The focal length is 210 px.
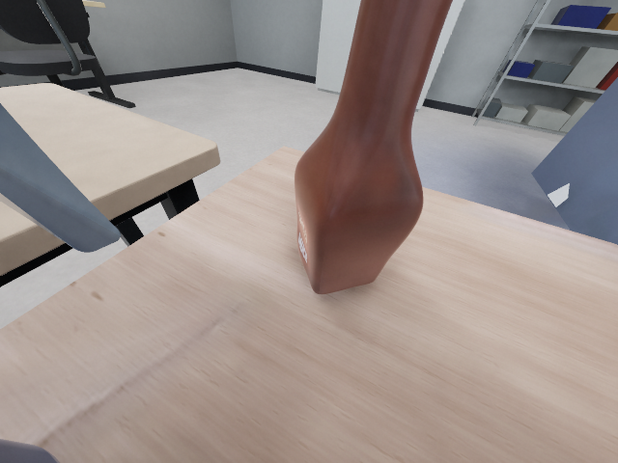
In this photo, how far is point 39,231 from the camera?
0.471 ft

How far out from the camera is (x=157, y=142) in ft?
0.782

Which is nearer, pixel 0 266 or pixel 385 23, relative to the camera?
pixel 385 23

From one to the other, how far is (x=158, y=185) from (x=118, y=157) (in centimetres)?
5.2

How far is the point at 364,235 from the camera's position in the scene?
0.063 m

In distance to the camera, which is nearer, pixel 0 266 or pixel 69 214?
pixel 69 214

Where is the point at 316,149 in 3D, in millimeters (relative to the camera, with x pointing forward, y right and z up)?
(63, 2, 24)

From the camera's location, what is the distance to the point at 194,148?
9.29 inches

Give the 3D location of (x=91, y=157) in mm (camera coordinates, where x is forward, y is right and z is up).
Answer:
(204, -207, 70)

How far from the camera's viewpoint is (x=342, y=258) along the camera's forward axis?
70mm

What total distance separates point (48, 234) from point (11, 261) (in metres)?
0.023

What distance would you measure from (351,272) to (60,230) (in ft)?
0.249

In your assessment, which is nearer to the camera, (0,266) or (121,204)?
(0,266)

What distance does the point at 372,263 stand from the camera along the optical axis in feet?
0.261

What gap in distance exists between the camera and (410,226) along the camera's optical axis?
67 millimetres

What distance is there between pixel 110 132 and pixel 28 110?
0.438 feet

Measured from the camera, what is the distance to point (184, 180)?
224 mm

